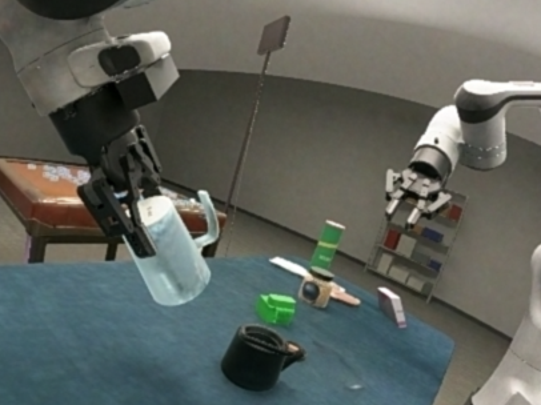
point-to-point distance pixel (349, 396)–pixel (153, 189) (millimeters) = 442
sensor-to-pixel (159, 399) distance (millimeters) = 366
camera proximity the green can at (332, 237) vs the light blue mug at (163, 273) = light blue mug
